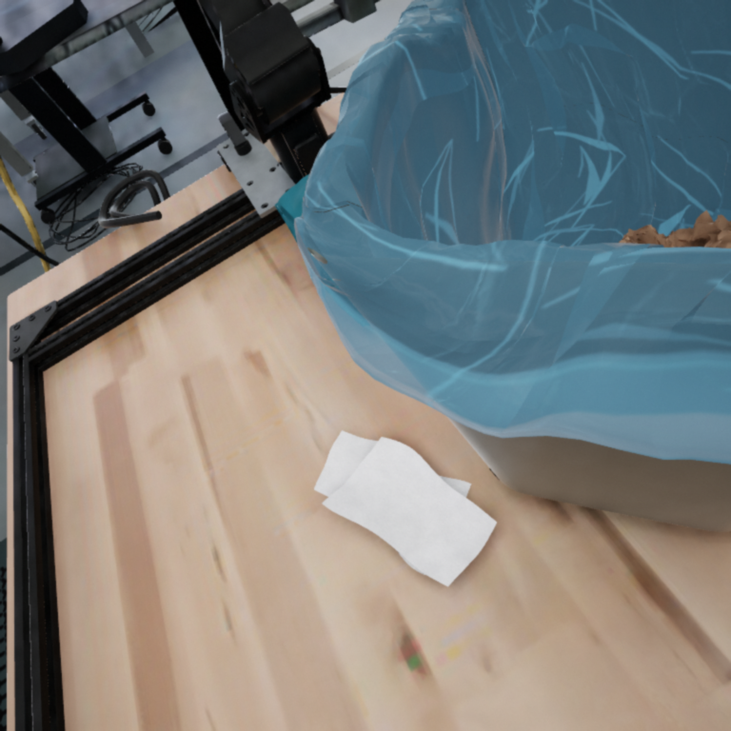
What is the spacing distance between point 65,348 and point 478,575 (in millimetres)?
483

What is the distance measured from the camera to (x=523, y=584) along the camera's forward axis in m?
0.313

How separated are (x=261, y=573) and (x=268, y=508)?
0.045 meters

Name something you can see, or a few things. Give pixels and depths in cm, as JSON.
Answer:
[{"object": "white sheet", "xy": [431, 542], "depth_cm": 33.8}]

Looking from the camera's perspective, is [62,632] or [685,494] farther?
[62,632]

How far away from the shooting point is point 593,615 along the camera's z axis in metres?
0.294

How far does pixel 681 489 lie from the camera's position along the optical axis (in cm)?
24.9

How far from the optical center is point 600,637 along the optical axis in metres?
0.287

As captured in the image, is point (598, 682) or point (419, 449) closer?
point (598, 682)

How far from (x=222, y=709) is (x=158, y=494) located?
17.0 centimetres

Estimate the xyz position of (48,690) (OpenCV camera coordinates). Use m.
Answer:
(-0.207, 0.212, 0.357)

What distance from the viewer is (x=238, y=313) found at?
53.1 cm

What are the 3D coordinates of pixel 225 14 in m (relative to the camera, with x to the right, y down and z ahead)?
(-0.120, -0.300, 0.469)

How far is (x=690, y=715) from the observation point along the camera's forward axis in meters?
0.258

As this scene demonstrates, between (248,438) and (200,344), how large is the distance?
0.133m

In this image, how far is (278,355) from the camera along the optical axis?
48.1 centimetres

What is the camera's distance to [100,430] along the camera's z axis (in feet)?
1.646

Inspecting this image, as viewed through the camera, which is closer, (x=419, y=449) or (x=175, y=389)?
(x=419, y=449)
